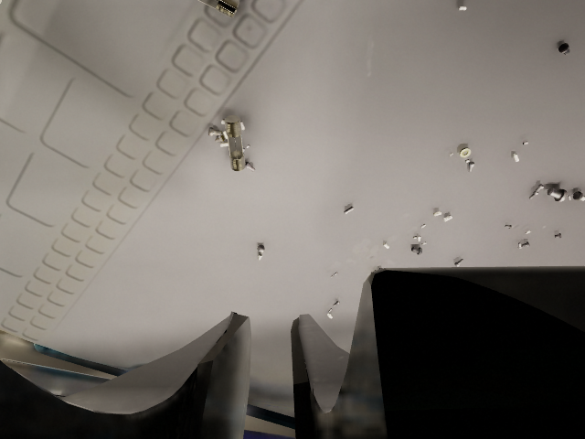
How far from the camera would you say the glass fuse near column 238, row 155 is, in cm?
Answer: 15.8
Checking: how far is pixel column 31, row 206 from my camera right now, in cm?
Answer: 17.2
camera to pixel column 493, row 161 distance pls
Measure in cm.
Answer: 17.8
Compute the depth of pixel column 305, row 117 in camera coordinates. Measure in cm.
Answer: 15.9
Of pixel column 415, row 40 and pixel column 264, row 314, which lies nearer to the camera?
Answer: pixel column 415, row 40
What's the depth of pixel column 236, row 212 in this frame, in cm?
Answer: 18.1
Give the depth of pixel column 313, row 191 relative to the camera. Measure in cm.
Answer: 17.9
